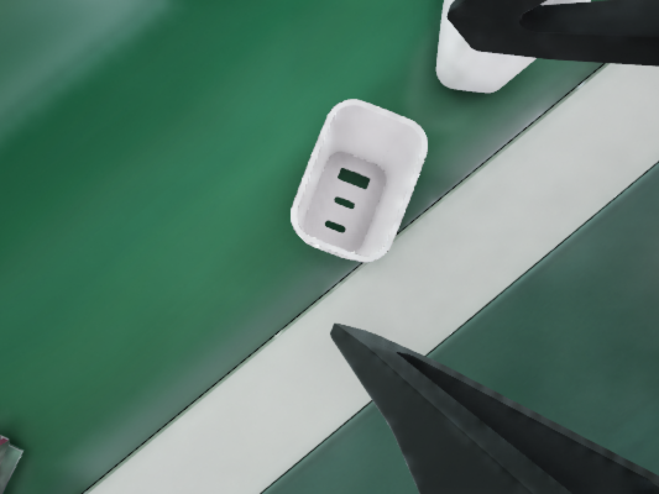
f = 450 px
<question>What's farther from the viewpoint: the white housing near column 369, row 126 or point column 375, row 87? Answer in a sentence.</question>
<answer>Seen from the camera, of the white housing near column 369, row 126 and point column 375, row 87 the further one is point column 375, row 87.</answer>
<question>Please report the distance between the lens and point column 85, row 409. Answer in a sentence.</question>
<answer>The camera sees point column 85, row 409 at a depth of 173 mm.</answer>
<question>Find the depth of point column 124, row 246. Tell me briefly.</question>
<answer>Point column 124, row 246 is at a depth of 175 mm.</answer>
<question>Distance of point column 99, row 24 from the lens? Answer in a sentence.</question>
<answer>The picture puts point column 99, row 24 at a depth of 176 mm.</answer>
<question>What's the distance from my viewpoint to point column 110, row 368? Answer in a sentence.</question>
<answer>Looking through the camera, point column 110, row 368 is about 173 mm away.</answer>
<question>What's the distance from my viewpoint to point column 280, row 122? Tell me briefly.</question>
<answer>Point column 280, row 122 sits 179 mm from the camera.</answer>
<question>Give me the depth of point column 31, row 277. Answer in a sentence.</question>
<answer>In camera coordinates, point column 31, row 277 has a depth of 173 mm.</answer>
